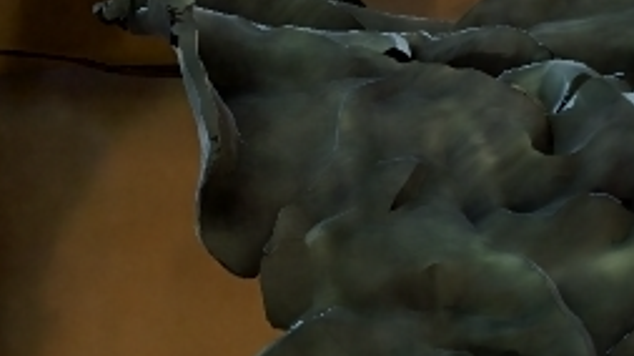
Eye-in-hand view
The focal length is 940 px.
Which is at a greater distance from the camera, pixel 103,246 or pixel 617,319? pixel 103,246
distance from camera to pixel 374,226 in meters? 0.191
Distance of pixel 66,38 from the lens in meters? 0.502
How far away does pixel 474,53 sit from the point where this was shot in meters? 0.238
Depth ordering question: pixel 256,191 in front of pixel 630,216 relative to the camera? No
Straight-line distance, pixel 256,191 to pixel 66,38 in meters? 0.325
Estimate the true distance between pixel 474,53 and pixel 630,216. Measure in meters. 0.075
